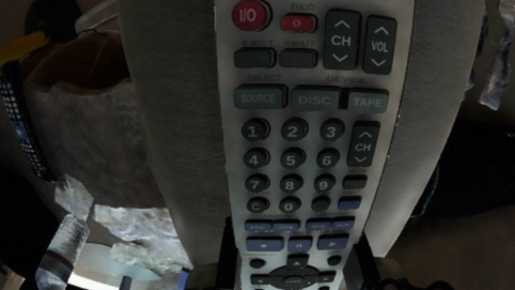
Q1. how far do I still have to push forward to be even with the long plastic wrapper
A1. About 223 mm

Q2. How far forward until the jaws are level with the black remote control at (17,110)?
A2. About 142 mm

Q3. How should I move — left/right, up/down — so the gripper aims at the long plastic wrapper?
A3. 356 mm right, then 116 mm up

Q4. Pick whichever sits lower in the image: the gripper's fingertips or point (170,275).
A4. Point (170,275)

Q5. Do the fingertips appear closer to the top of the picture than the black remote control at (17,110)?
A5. No

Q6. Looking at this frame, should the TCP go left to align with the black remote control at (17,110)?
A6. Yes

